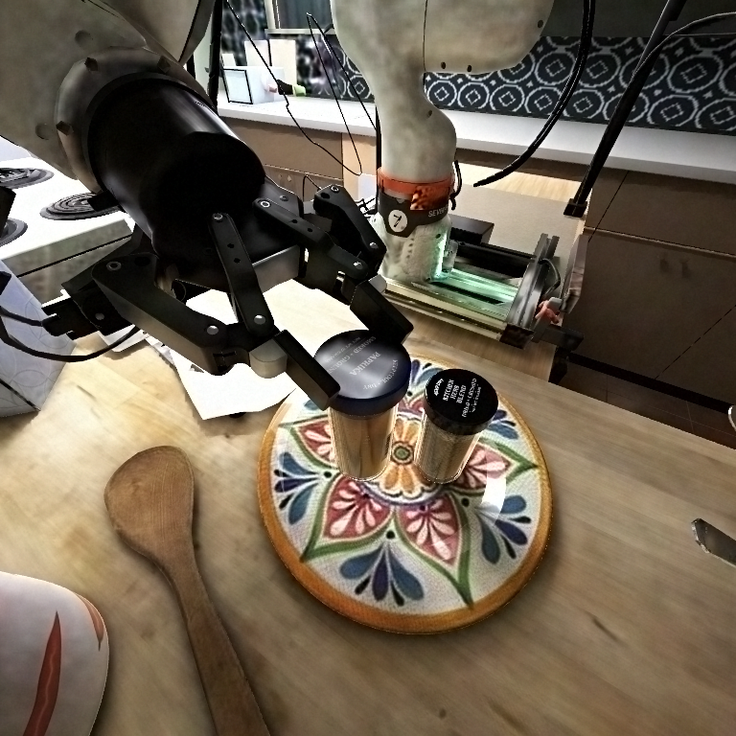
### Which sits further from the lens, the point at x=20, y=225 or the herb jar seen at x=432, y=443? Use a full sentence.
Between the herb jar seen at x=432, y=443 and the point at x=20, y=225, the object deeper in the scene is the point at x=20, y=225.

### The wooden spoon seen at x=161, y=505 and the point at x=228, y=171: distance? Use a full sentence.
The distance of the wooden spoon seen at x=161, y=505 from the point at x=228, y=171 is about 26.5 cm.

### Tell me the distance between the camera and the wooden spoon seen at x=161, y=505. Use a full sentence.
The wooden spoon seen at x=161, y=505 sits 25.6 cm from the camera.

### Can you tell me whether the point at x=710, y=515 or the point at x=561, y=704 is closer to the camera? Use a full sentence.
Depth-wise, of the point at x=710, y=515 and the point at x=561, y=704, the nearer is the point at x=561, y=704.

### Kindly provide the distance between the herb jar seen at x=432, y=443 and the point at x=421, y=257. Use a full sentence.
Taking depth into account, the herb jar seen at x=432, y=443 and the point at x=421, y=257 are 39.2 cm apart.

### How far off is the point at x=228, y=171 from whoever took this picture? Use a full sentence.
In camera coordinates, the point at x=228, y=171 has a depth of 15.3 cm.

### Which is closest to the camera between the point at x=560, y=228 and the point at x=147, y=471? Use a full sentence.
Of the point at x=147, y=471 and the point at x=560, y=228, the one nearer the lens is the point at x=147, y=471.

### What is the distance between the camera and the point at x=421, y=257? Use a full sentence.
Measured from the camera, the point at x=421, y=257 is 52.4 cm away.

